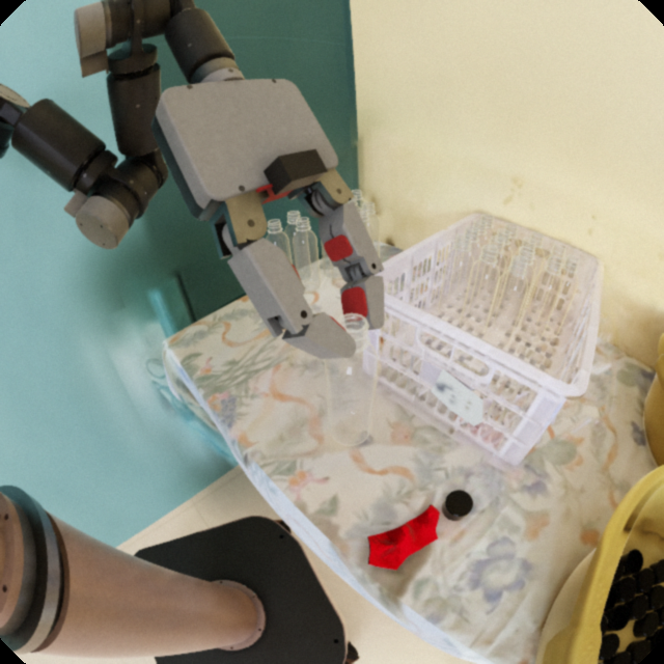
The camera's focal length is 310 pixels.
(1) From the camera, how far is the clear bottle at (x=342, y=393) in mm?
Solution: 295
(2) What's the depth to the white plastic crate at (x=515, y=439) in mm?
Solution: 328
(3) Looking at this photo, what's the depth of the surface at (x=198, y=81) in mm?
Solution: 193
